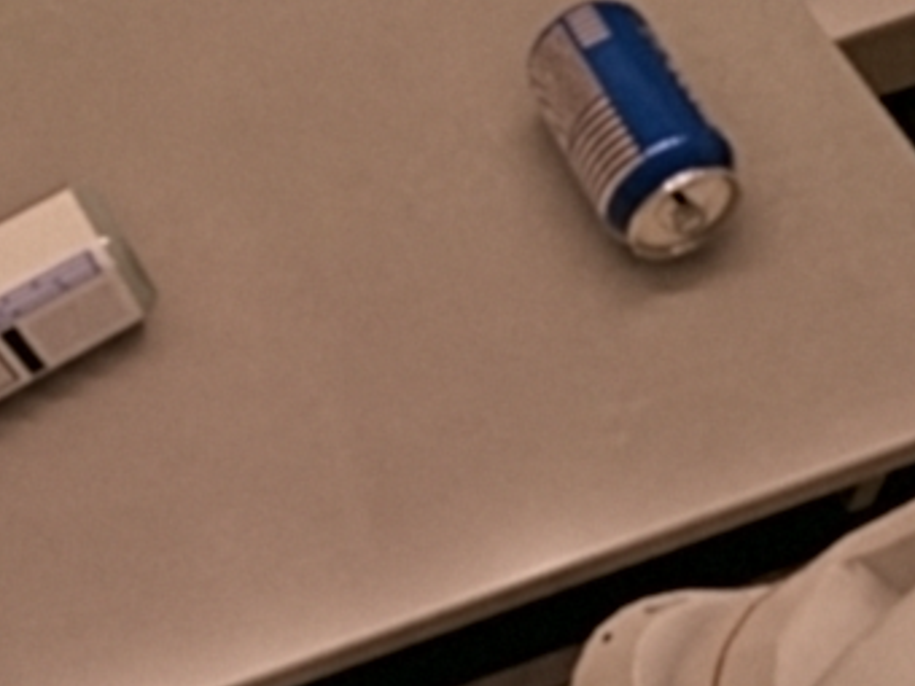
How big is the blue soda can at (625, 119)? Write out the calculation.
Actual size: about 12.9 cm
Opposite edges: (554, 13), (706, 241)
Size in pixels = sqrt((706 - 554)^2 + (241 - 13)^2) = 274 px
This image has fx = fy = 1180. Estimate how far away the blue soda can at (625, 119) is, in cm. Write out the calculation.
Distance from the camera = focal length * actual size / size in pixels = 1180 * 12.9 / 274 = 55.6 cm
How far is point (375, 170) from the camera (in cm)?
60.5
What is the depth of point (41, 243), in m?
0.53
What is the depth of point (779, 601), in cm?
26.6
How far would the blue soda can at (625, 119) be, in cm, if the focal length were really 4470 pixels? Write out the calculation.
Distance from the camera = focal length * actual size / size in pixels = 4470 * 12.9 / 274 = 210.4 cm
